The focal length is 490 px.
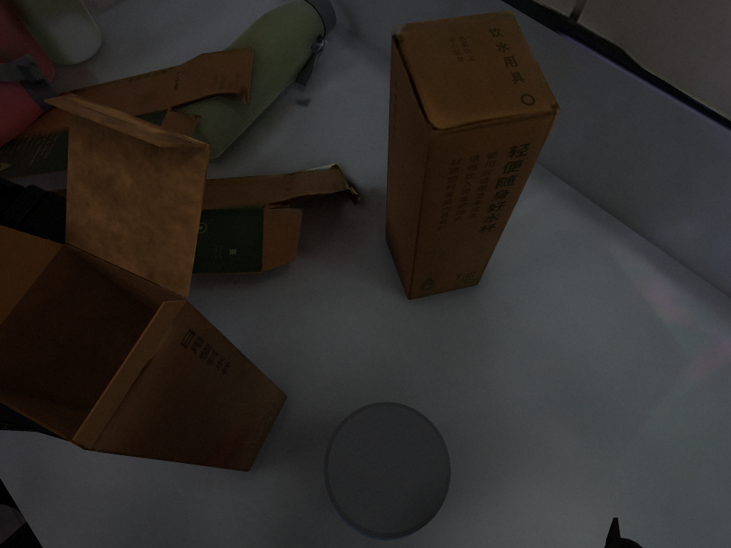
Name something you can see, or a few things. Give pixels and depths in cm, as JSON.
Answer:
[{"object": "standing brown box", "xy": [457, 158], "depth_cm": 23.6}, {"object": "brown cardboard box", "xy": [168, 399], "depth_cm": 19.9}, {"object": "water bottle", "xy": [385, 439], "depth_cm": 17.0}]

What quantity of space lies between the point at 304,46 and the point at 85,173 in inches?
13.59

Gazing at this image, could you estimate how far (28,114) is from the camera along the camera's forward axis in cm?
45.3

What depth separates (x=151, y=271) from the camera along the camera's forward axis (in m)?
0.18

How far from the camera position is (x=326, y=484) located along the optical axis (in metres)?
0.17

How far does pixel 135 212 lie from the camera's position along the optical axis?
0.18 m

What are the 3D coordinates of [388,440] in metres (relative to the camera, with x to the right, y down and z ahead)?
(0.008, 0.058, 0.170)

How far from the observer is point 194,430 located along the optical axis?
9.21 inches

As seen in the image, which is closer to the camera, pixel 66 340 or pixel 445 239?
pixel 66 340

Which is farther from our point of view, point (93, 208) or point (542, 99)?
point (542, 99)

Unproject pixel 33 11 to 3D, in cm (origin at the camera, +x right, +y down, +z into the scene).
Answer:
(-31.0, -24.6, 45.4)

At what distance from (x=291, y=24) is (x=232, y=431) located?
37.1cm

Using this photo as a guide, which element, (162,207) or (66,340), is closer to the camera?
(162,207)

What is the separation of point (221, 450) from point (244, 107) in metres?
0.30

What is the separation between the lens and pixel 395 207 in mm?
346

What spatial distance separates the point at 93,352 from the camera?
0.24 meters

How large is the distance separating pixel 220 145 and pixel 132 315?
231mm

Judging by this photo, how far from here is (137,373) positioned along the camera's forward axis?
169 mm
